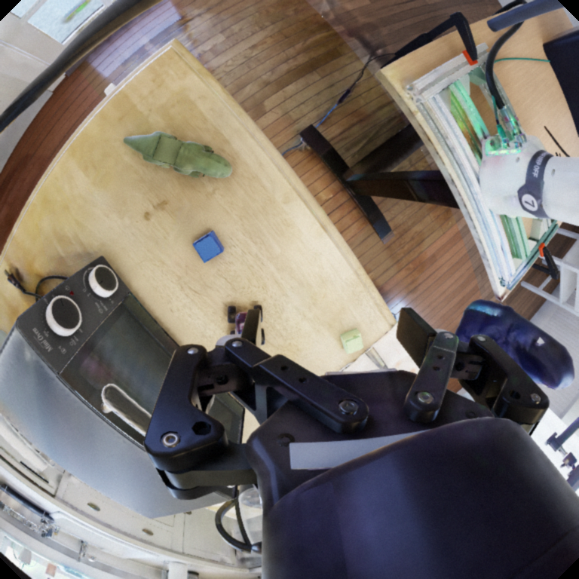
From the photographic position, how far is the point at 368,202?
3.813ft

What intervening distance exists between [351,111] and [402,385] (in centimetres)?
139.2

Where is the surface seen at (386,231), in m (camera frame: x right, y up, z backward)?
(0.469, 0.279, -1.240)

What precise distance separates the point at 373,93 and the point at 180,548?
2789mm

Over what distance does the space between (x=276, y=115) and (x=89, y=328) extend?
119.5 centimetres

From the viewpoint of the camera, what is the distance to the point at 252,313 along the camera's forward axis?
0.148 m

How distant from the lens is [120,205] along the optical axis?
0.329 metres

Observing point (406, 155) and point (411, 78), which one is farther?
point (406, 155)

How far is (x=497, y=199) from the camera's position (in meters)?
0.384

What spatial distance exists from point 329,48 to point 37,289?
59.00 inches

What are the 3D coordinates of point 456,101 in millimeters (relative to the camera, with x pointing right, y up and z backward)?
(304, 343, -346)

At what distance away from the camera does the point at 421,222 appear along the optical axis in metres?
1.371

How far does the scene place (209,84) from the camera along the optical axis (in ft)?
0.951

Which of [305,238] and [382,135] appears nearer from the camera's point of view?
[305,238]

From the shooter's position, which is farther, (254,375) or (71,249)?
(71,249)

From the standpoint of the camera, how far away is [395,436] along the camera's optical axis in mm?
65

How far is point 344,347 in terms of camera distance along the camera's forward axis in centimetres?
45.4
